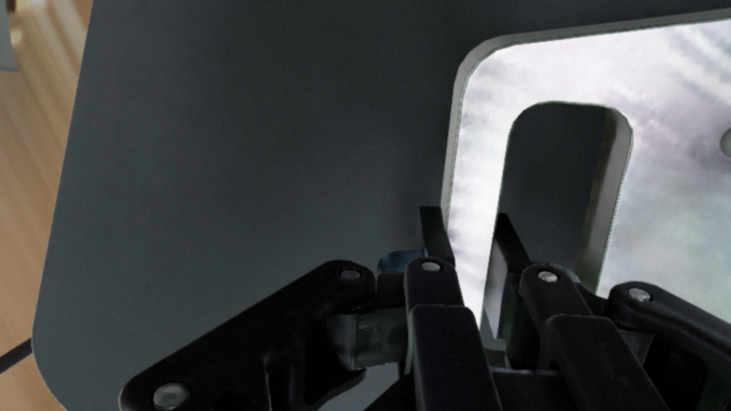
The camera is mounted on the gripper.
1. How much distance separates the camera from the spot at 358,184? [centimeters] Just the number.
25.1
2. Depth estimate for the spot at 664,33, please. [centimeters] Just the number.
13.0
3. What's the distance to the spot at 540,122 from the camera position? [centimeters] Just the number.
21.9
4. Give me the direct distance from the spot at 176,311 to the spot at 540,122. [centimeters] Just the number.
21.7
